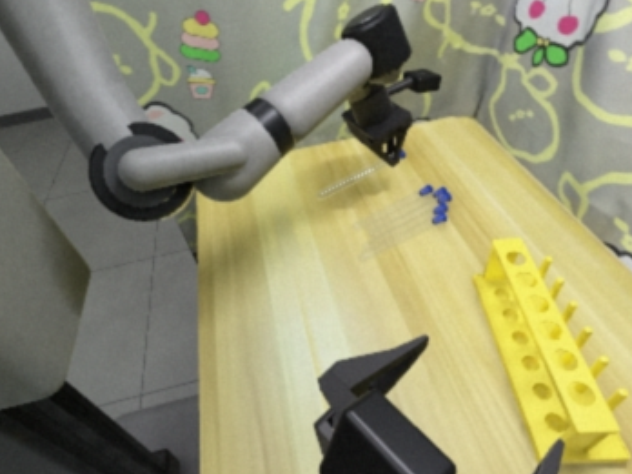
point (429, 453) depth value ... 148 mm
estimated depth of the yellow test tube rack seen at (509, 298) ... 525 mm
camera range to the clear test tube seen at (320, 197) ... 626 mm
camera depth of point (396, 275) ... 585 mm
point (318, 109) camera distance ... 396 mm
